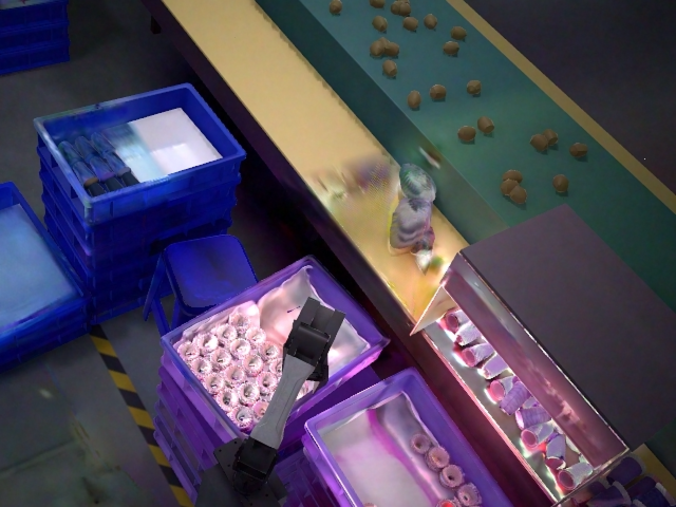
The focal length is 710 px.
Seen from the camera, the purple tray at (x=359, y=323) lies at a depth of 2.18 meters.
Seen from the camera, the stacked blue crates at (x=145, y=280) lies at a depth of 2.55 meters.
Seen from the camera, the spot at pixel (x=237, y=336) lies at a depth of 2.10 meters.
